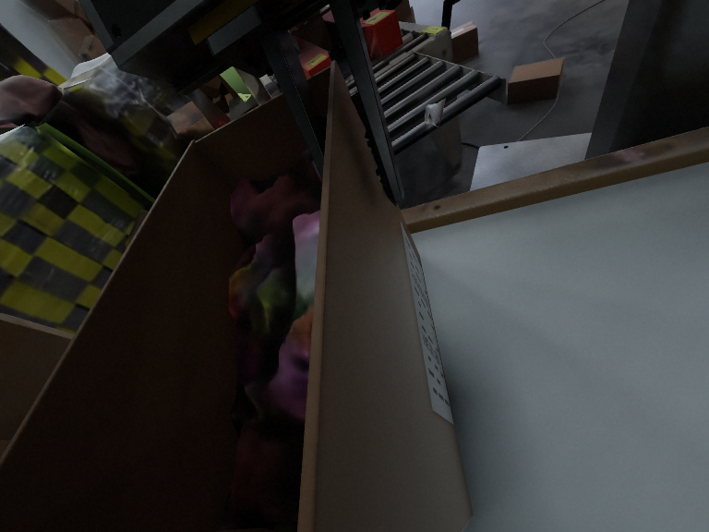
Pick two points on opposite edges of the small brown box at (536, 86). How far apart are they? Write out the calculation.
True span ≈ 17.6 cm
Edges: (534, 63), (538, 100)
Span in the image = √((538 - 534)² + (100 - 63)²) = 37 px
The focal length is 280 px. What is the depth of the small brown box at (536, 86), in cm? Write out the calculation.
Depth = focal length · true span / span in the image = 280 · 17.6 / 37 = 133.2 cm
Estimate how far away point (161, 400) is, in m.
0.119
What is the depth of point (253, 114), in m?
0.161
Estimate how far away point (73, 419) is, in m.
0.092
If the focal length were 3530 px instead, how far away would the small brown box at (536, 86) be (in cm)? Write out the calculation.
Depth = focal length · true span / span in the image = 3530 · 17.6 / 37 = 1679.1 cm
